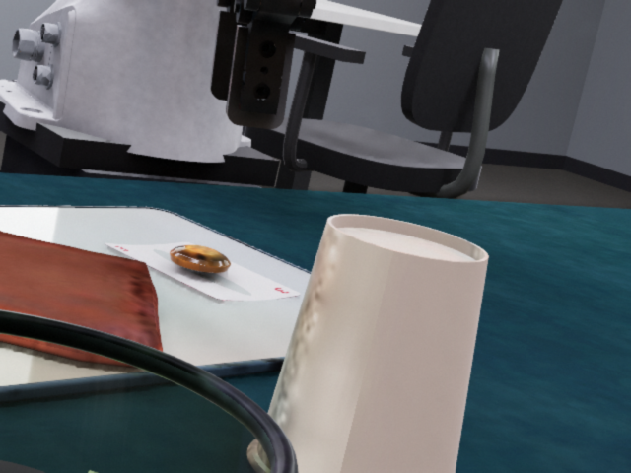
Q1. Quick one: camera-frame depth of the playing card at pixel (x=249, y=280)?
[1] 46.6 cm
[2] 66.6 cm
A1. 2

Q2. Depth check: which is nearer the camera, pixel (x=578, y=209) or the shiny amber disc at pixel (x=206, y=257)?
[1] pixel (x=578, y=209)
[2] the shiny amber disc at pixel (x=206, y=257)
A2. 2

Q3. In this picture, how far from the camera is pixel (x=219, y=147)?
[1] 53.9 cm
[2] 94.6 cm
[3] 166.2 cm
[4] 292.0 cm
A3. 2

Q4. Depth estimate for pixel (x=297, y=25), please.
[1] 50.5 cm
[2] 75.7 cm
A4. 1

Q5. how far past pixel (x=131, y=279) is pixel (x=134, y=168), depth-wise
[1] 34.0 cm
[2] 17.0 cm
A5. 1

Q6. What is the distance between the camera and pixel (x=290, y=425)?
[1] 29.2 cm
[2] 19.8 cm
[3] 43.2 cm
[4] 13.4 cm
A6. 3

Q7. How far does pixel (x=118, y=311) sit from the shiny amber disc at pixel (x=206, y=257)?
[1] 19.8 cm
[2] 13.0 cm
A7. 2

